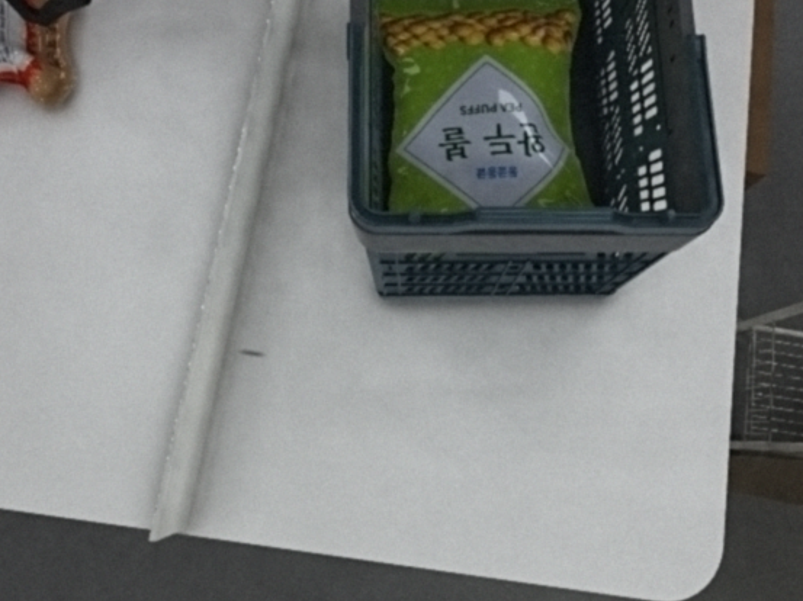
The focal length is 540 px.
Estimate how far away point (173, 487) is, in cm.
37.2
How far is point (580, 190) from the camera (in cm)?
41.7
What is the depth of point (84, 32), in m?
0.46
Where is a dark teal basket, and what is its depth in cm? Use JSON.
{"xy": [577, 273], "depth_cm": 38.4}
